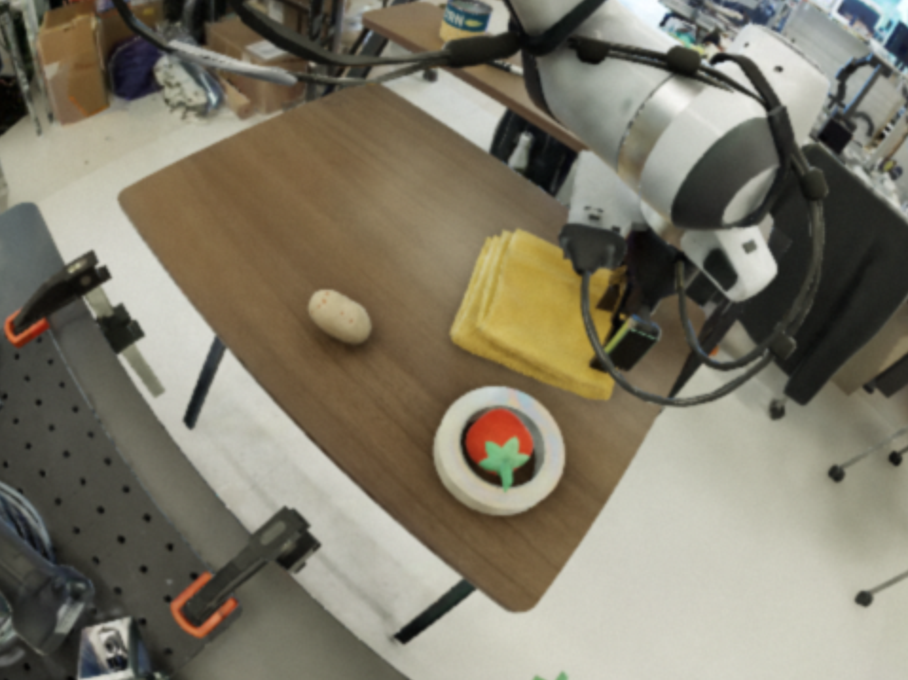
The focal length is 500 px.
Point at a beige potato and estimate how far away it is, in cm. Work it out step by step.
Pixel: (355, 322)
Endpoints: (309, 301), (369, 331)
Span in the image = √((369 - 309)² + (331 - 301)²) = 67 px
Actual span ≈ 6.2 cm
Depth = focal length · actual span / span in the image = 500 · 6.2 / 67 = 46.3 cm
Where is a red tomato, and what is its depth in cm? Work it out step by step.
Pixel: (503, 455)
Endpoints: (476, 420), (521, 464)
Span in the image = √((521 - 476)² + (464 - 420)²) = 63 px
Actual span ≈ 5.2 cm
Depth = focal length · actual span / span in the image = 500 · 5.2 / 63 = 41.3 cm
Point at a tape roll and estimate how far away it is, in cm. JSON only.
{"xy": [554, 451], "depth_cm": 41.1}
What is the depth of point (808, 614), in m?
0.967
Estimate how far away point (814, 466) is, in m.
1.312
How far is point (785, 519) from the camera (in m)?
1.168
